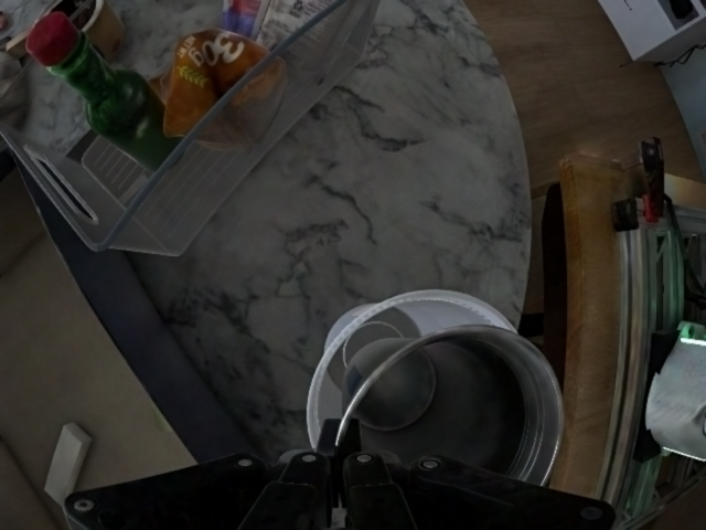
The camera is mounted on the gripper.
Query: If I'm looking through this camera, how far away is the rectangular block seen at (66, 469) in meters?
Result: Maybe 0.222 meters.
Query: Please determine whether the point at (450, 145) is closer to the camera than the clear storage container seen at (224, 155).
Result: no
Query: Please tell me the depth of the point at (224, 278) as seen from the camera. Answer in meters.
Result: About 0.278 meters.
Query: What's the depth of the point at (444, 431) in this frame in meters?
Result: Estimated at 0.203 meters.
